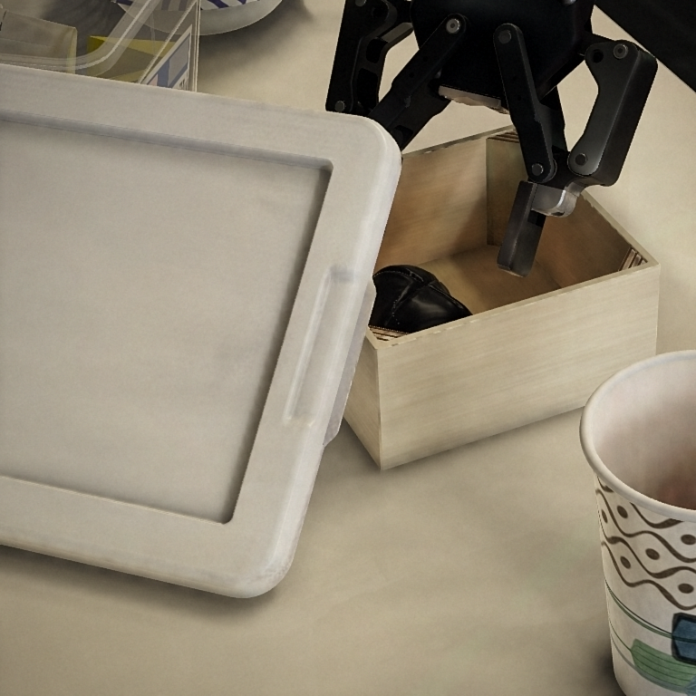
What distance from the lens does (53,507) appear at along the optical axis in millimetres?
804

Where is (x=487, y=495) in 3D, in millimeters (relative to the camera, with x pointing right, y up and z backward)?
(57, -61, -831)

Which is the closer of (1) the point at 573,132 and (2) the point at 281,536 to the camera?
(2) the point at 281,536

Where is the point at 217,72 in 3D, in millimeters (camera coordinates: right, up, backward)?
(-73, 154, -1124)

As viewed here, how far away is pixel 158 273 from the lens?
2.740 feet

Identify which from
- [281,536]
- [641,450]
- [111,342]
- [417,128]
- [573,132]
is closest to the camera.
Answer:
[641,450]

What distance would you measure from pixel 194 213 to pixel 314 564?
156 mm

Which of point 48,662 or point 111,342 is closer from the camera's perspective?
point 48,662

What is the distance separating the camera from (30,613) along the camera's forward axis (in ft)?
2.586

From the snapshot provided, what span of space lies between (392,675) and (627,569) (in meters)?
0.113

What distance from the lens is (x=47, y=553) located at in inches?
31.89

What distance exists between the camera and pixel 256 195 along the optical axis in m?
0.837

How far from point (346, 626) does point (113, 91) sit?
0.254m

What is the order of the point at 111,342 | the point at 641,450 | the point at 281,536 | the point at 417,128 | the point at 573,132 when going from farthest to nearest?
the point at 573,132
the point at 417,128
the point at 111,342
the point at 281,536
the point at 641,450

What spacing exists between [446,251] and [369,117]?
10.9 centimetres

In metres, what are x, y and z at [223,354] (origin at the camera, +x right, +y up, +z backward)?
(-0.050, -0.003, -0.816)

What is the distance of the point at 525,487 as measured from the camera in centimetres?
83.4

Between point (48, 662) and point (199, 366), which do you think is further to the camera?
point (199, 366)

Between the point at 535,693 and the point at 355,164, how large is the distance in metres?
0.228

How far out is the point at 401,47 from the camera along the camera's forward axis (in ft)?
3.731

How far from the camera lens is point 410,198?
93.6 cm

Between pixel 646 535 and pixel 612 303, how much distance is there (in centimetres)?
19.8

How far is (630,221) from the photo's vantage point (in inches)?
38.83
